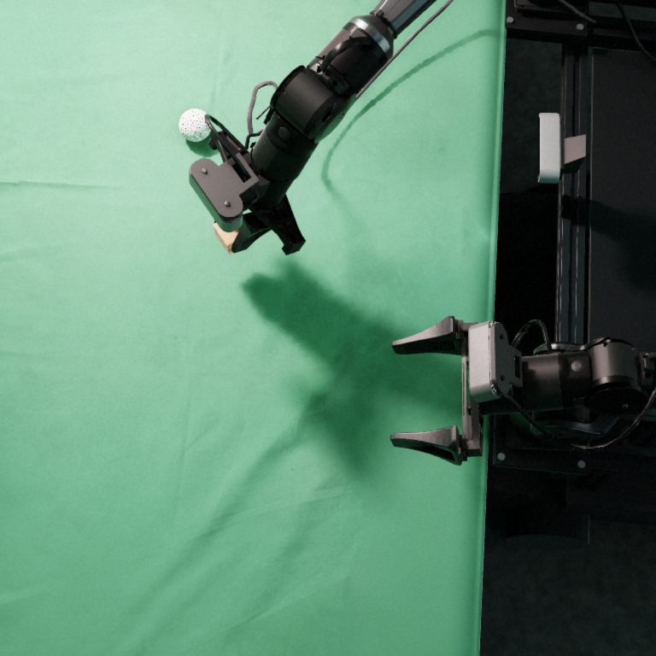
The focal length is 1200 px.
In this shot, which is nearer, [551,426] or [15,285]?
[551,426]

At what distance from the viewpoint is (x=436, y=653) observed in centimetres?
130.2

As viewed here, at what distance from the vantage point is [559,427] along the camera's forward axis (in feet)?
4.084

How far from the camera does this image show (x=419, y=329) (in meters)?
1.427

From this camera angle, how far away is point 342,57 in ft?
3.911

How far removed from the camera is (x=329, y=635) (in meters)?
1.304

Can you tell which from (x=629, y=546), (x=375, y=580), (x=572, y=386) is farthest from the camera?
(x=629, y=546)

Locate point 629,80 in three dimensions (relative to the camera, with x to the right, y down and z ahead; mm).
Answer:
(405, -333, 1610)

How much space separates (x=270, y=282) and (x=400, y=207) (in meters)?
0.189

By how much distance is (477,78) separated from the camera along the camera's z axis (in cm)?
154.5

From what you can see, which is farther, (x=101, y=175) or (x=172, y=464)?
(x=101, y=175)

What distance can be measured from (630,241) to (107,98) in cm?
69.0

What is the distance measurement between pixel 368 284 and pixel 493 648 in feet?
2.876

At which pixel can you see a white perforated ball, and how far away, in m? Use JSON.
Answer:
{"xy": [185, 131], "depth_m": 1.468}

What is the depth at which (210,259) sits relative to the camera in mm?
1444

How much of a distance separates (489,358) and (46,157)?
0.644 m

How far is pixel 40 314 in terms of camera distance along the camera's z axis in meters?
1.411

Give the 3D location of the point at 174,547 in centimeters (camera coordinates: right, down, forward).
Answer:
(-17.0, 24.4, 132.7)
